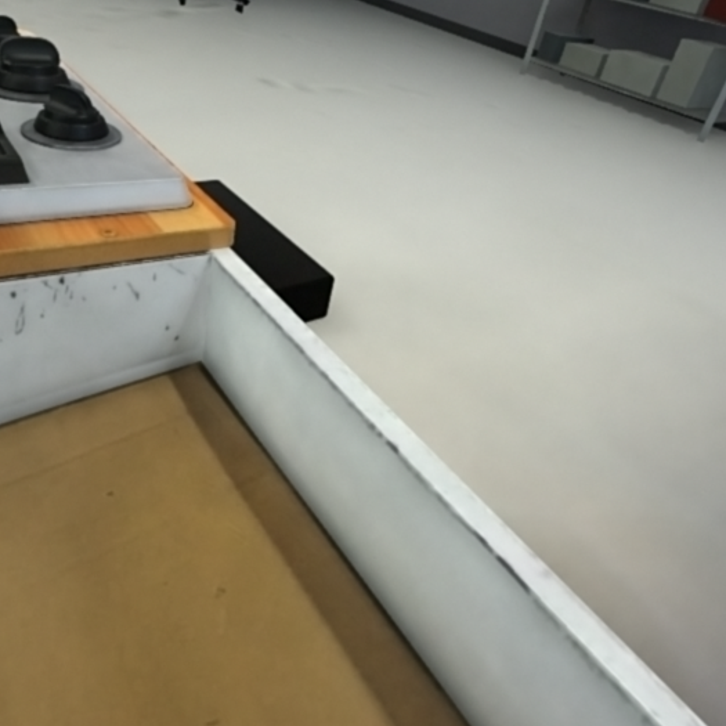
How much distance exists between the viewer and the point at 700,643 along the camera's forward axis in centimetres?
90.2

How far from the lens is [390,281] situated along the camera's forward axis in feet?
5.026

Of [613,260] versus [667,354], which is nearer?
[667,354]

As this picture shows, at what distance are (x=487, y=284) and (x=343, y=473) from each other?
141.8 cm

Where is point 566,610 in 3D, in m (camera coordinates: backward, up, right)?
(-0.189, -0.067, 0.055)

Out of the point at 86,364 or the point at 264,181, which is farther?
the point at 264,181

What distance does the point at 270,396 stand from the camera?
293 mm

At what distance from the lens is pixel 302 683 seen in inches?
9.06

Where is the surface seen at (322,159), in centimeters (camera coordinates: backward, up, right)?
(-212.1, 66.3, -13.2)

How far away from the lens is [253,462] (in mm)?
300

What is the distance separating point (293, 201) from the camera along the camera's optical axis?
1799 millimetres

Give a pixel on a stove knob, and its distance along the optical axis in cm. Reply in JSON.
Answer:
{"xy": [56, 116], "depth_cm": 31.1}

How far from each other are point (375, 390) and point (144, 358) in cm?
87.3

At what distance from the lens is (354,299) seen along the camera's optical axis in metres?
1.431

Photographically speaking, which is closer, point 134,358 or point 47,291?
point 47,291

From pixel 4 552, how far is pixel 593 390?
1.230m

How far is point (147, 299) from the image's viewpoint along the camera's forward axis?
0.303 metres

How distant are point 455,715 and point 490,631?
0.042 m
